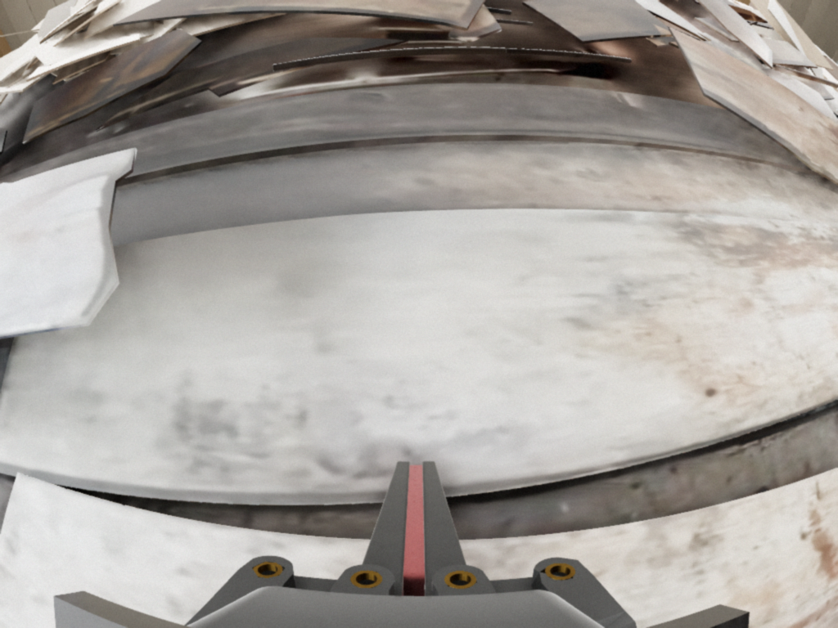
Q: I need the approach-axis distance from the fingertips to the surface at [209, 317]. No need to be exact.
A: 4 cm
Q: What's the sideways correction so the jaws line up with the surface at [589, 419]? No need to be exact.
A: right: 7 cm
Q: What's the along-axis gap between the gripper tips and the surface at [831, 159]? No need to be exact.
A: 10 cm
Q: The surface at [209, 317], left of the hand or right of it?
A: left
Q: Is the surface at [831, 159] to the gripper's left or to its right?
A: right
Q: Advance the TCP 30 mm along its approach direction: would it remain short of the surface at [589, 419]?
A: nope
